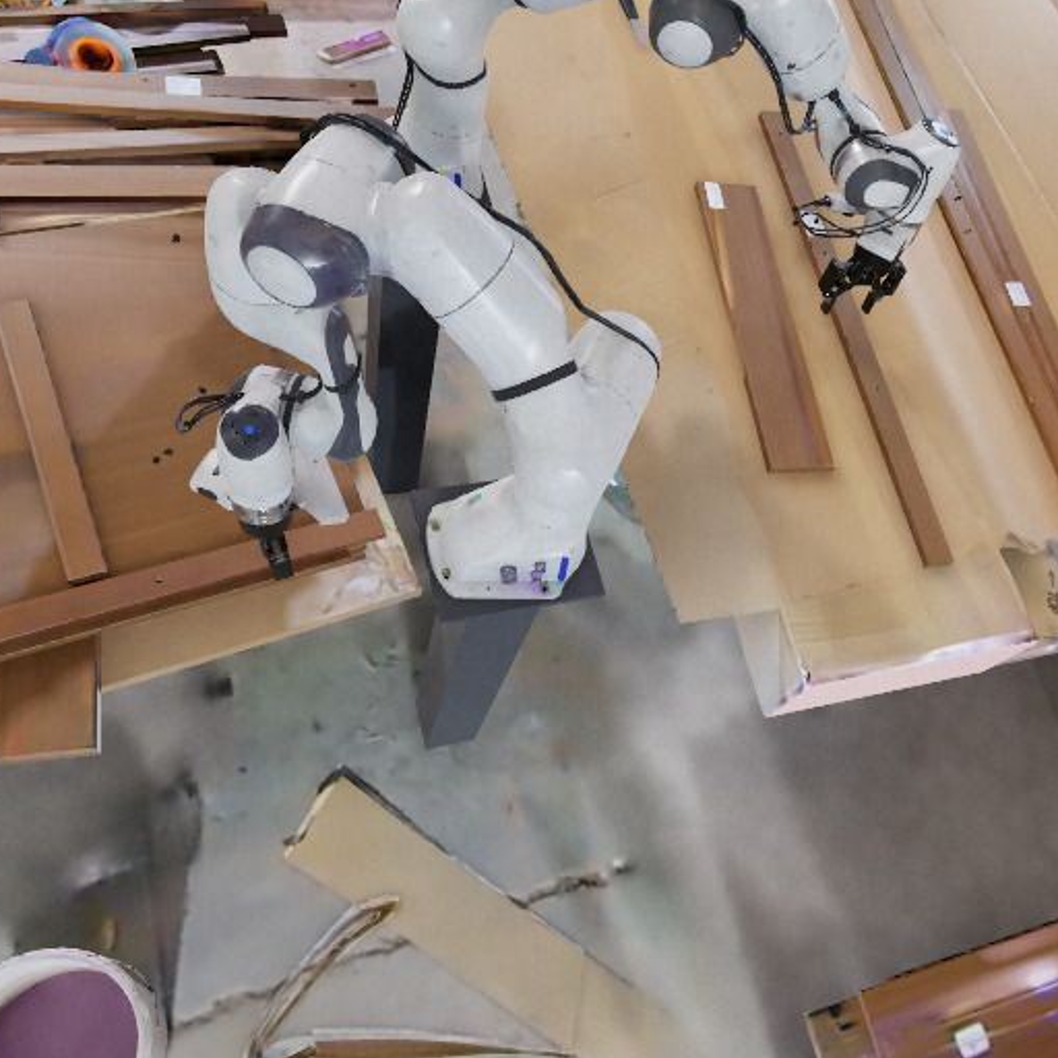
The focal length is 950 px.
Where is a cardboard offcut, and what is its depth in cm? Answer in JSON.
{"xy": [424, 887], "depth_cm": 203.4}
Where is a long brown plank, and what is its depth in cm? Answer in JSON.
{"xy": [999, 317], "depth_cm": 202.2}
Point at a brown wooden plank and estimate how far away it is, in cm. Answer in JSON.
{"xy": [906, 488], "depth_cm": 156.1}
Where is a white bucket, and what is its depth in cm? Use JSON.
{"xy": [83, 1048], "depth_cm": 162.9}
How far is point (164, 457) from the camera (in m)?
1.484
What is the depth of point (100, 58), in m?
1.848
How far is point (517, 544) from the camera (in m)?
1.233
